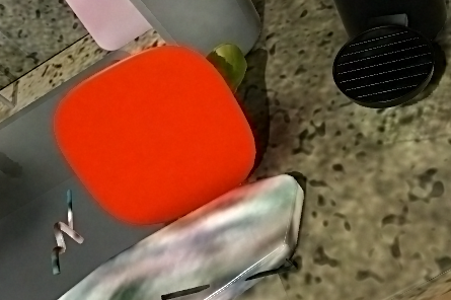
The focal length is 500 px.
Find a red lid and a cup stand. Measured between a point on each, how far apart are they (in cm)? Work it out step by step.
Red lid: at (192, 145), depth ≈ 52.0 cm
Cup stand: at (401, 58), depth ≈ 45.8 cm
Offset across the image ≈ 21.2 cm
Depth offset = 52.0 - 45.8 = 6.2 cm
Straight-line distance = √(offset across the image² + depth offset²) = √(21.2² + 6.2²) = 22.1 cm
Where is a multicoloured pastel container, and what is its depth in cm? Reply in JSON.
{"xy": [270, 210], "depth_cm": 47.5}
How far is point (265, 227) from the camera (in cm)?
46.7
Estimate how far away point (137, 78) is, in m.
0.492
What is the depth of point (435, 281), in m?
0.410
